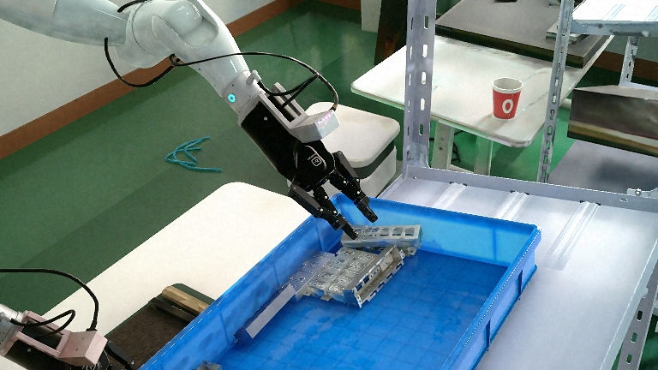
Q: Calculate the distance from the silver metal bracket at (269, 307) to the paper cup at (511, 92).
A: 4.9 ft.
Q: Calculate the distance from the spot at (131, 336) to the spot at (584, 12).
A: 5.2 ft.
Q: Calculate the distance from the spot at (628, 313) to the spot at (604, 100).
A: 4.7 ft.
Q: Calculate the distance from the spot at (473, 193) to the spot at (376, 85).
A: 4.4 ft.
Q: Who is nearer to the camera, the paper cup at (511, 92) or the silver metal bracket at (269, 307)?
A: The silver metal bracket.
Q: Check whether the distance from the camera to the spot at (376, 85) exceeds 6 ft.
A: Yes.
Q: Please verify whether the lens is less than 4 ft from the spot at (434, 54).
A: No.
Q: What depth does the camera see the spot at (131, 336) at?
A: 5.0 ft.
